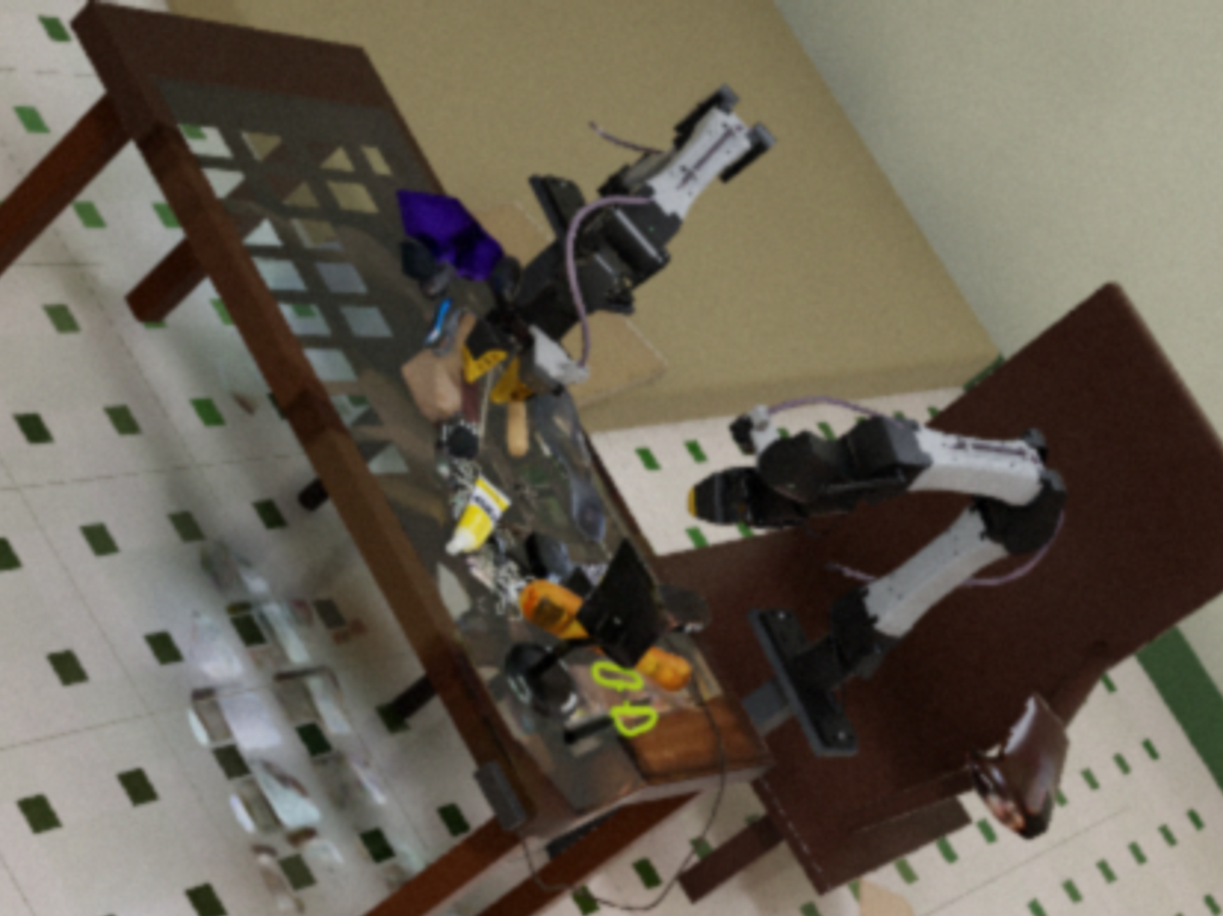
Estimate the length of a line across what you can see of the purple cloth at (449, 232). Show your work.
Real size ~ 14.7 cm
Edges: (401, 189), (492, 270)
Apparent size = sqrt((492 - 401)**2 + (270 - 189)**2) = 122 px
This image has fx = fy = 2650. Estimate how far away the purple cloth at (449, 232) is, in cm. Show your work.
Distance from the camera = focal length * real size / apparent size = 2650 * 14.7 / 122 = 319.3 cm
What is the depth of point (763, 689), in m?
3.331
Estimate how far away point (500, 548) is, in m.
2.940
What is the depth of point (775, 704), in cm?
332.2
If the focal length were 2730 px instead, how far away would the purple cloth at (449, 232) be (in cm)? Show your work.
Distance from the camera = focal length * real size / apparent size = 2730 * 14.7 / 122 = 328.9 cm
